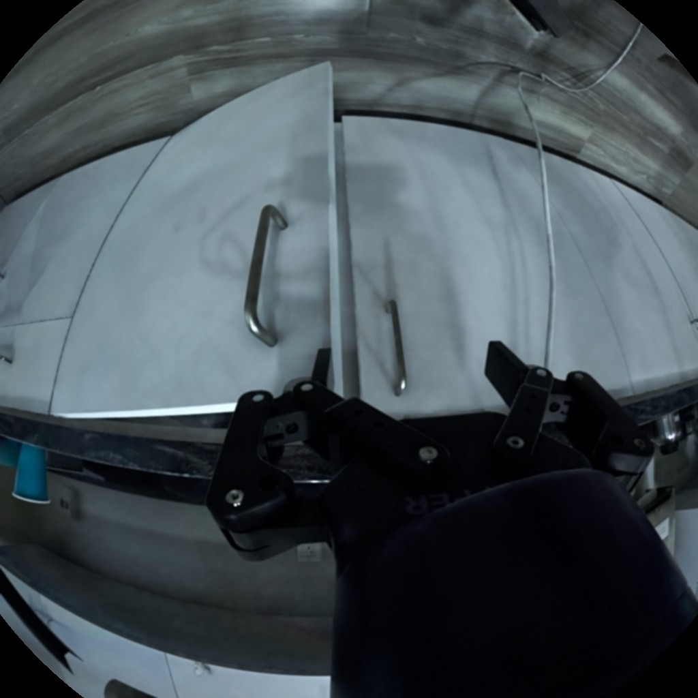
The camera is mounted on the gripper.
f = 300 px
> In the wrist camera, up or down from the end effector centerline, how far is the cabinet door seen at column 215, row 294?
up by 19 mm
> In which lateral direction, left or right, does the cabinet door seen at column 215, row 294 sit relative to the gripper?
left
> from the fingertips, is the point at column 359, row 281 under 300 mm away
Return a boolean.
true
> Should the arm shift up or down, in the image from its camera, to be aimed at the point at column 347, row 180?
up
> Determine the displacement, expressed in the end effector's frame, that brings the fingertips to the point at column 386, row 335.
right by 8 mm; down by 56 mm; forward by 166 mm
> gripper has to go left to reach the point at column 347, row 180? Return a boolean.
true
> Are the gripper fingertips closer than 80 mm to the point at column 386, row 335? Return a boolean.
false
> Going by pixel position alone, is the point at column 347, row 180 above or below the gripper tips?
above
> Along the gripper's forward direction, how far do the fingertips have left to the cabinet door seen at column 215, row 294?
63 mm
